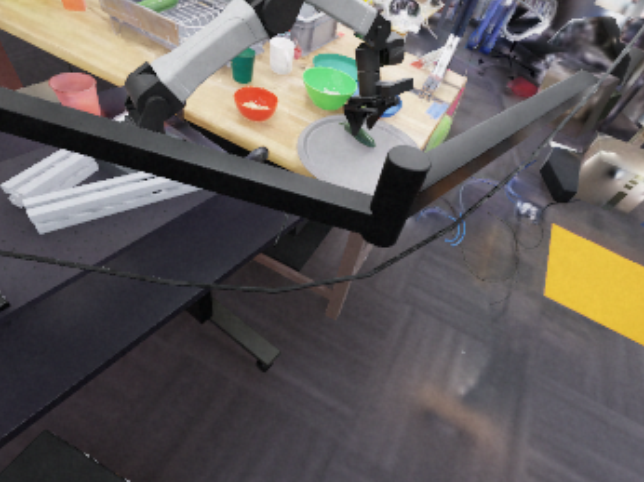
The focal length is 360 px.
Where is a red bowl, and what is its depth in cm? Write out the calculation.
Position in the image: (263, 99)
Endpoints: (234, 93), (275, 113)
Span in pixels = √((275 − 234)² + (113 − 93)²) = 46 px
Real span ≈ 11.6 cm
Depth = focal length × real span / span in pixels = 360 × 11.6 / 46 = 90.8 cm
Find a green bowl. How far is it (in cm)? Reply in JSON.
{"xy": [326, 79], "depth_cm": 109.6}
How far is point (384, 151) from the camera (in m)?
0.987
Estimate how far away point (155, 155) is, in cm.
21.4
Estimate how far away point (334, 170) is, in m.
0.888
